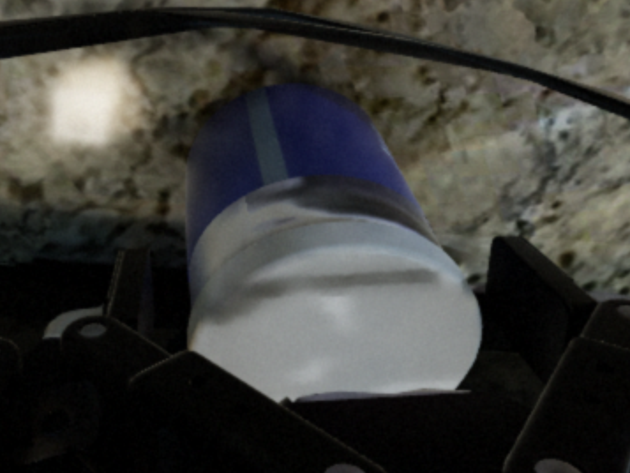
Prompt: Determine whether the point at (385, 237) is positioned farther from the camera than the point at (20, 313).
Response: no

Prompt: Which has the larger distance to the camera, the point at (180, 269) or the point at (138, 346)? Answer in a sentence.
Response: Given the point at (180, 269) and the point at (138, 346), the farther one from the lens is the point at (180, 269).

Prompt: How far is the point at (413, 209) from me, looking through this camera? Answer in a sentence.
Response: In camera coordinates, the point at (413, 209) has a depth of 0.157 meters.

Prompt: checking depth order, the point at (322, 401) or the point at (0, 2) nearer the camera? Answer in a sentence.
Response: Of the point at (322, 401) and the point at (0, 2), the lower depth value goes to the point at (322, 401).

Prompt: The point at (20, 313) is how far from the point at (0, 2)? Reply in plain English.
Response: Straight-line distance, the point at (0, 2) to the point at (20, 313): 0.098 meters.

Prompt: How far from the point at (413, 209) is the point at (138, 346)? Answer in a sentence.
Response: The Euclidean distance from the point at (138, 346) to the point at (413, 209) measures 0.077 meters.

